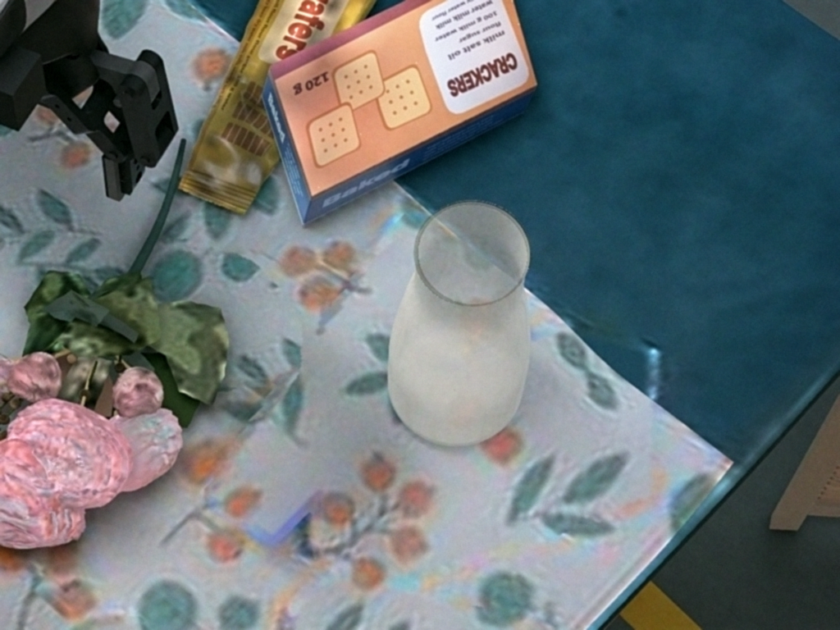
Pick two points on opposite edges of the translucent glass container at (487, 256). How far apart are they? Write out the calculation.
Physical size ≈ 7.7 cm
Opposite edges: (393, 323), (529, 323)
Size in the image = 529 − 393 = 136 px
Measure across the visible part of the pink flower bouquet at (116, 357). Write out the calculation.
Physical size ≈ 12.0 cm
Opposite edges: (29, 300), (195, 409)
Size in the image = √((195 − 29)² + (409 − 300)²) = 199 px
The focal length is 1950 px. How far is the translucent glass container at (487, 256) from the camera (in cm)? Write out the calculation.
Depth = focal length × physical size / size in the image = 1950 × 7.7 / 136 = 110.4 cm
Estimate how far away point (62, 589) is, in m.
1.119
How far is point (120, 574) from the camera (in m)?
1.123
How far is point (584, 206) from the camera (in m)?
1.222
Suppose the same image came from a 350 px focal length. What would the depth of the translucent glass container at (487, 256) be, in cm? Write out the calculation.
Depth = focal length × physical size / size in the image = 350 × 7.7 / 136 = 19.8 cm
